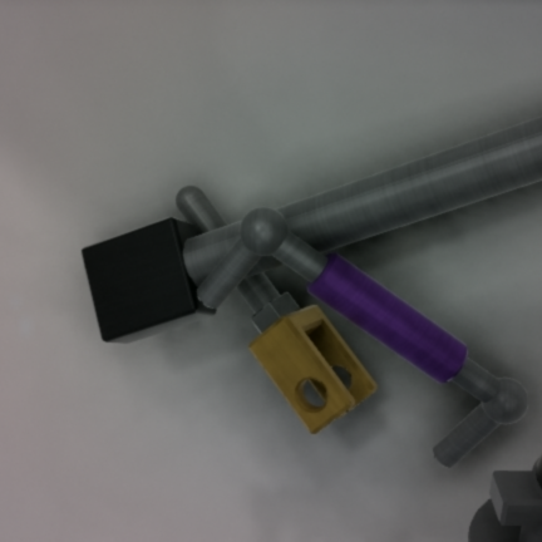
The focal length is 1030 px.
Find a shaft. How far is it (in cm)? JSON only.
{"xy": [491, 158], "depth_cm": 19.9}
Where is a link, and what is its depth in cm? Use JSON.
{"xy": [392, 323], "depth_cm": 20.9}
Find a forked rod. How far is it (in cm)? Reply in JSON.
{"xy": [297, 331], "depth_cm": 21.7}
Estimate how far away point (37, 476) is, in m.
0.271
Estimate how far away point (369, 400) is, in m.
0.236
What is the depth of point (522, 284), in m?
0.219
